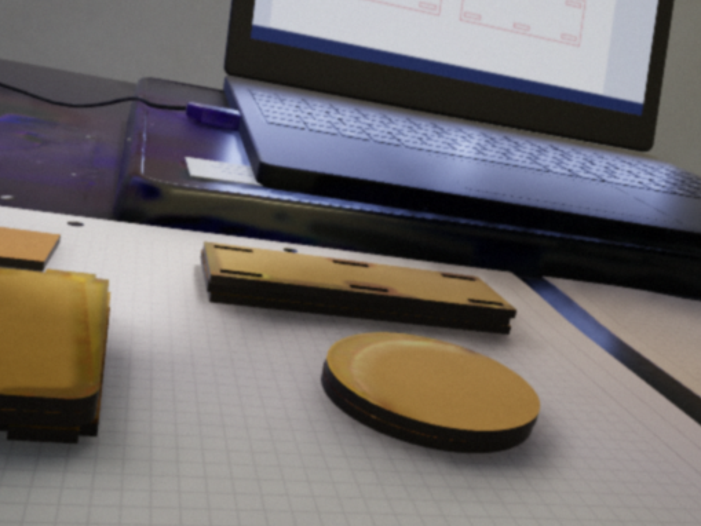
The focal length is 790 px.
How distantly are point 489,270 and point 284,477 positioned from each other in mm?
206

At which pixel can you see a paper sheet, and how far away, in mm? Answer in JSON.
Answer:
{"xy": [668, 332], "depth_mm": 314}

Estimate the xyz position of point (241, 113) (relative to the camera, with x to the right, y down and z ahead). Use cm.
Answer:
(-5.9, -8.1, 42.9)

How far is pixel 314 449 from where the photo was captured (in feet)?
0.555

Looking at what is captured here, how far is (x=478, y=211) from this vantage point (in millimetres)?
353

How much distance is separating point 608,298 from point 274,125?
0.618 feet

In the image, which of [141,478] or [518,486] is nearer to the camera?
[141,478]

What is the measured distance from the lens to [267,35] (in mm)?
567

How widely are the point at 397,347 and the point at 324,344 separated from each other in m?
0.023

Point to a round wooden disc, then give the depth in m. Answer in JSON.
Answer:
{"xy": [420, 439], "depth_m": 0.178}

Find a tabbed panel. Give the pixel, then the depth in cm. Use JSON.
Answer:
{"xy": [17, 333], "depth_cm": 17.1}

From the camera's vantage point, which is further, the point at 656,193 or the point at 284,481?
the point at 656,193

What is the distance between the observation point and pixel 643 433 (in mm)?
213

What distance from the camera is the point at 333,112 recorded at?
50.2cm

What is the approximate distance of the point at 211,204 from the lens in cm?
31.0

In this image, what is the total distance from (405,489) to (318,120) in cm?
32.8

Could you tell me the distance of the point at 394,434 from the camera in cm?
17.9

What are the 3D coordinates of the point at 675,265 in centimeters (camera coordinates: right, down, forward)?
(15.6, 0.1, 37.8)

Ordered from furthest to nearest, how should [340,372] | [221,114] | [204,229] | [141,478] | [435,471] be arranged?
[221,114], [204,229], [340,372], [435,471], [141,478]

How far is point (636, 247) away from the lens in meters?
0.375
